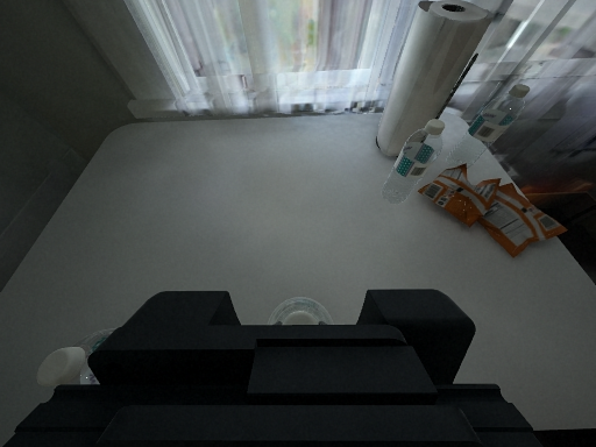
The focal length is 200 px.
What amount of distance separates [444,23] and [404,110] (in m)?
0.15

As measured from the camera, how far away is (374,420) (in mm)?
26

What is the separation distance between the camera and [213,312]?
0.144ft

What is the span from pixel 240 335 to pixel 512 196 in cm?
65.4

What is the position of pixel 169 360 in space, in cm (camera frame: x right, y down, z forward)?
(-2.4, 2.5, 3.6)

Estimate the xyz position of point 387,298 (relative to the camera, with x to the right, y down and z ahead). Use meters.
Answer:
(0.021, 0.018, 0.047)

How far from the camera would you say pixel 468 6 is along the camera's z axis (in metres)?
0.36

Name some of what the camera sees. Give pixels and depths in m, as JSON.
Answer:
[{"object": "orange snack bag", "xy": [445, 193], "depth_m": 0.451}, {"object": "paper towel roll", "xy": [425, 93], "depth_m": 0.425}, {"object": "water bottle", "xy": [491, 114], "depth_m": 0.420}]

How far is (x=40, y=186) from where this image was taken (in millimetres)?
744

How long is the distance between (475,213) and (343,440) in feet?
1.87

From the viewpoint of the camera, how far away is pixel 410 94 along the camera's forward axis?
433 millimetres

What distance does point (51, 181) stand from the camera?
78.1 cm

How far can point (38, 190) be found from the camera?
74.1 centimetres

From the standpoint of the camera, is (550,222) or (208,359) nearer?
(208,359)

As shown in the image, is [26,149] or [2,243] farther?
[26,149]

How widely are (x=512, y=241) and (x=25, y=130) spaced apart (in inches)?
59.84

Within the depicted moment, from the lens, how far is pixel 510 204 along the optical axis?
439 mm

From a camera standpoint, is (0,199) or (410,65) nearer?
(410,65)
